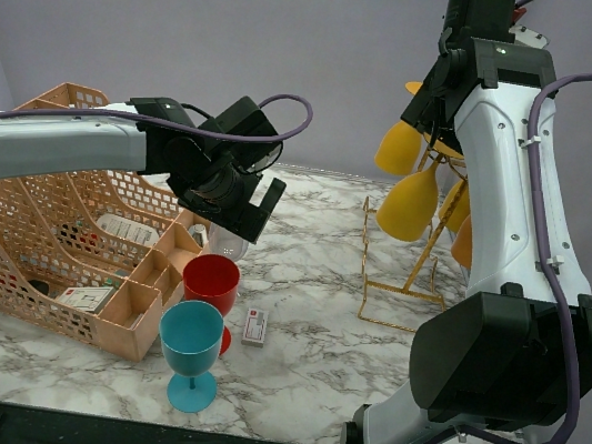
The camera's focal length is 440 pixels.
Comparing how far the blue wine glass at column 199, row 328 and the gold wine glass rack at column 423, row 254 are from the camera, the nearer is the blue wine glass.
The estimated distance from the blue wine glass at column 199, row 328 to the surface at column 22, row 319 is 33 cm.
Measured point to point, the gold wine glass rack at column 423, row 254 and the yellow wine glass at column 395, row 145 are 23 cm apart.
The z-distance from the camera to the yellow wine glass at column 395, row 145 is 87 cm.
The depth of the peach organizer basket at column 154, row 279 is 78 cm.
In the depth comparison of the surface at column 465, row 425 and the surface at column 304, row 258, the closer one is the surface at column 465, row 425.
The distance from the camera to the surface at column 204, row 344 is 64 cm.
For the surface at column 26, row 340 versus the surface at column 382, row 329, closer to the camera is the surface at column 26, row 340.
